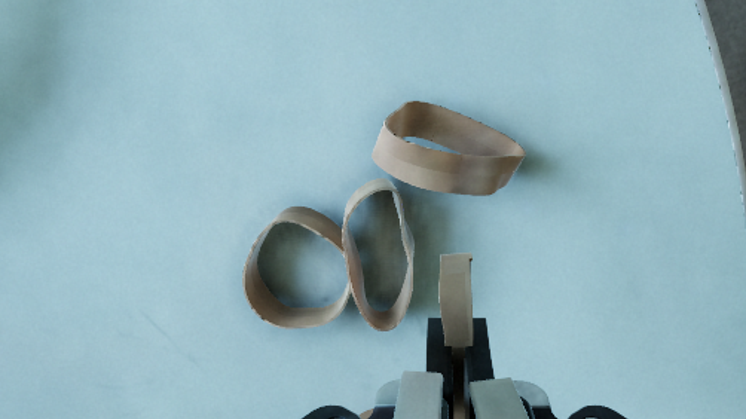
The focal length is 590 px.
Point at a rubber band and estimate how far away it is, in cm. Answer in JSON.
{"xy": [354, 266], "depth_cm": 21.0}
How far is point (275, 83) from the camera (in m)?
0.200
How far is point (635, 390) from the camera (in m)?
0.240
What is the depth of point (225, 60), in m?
0.197
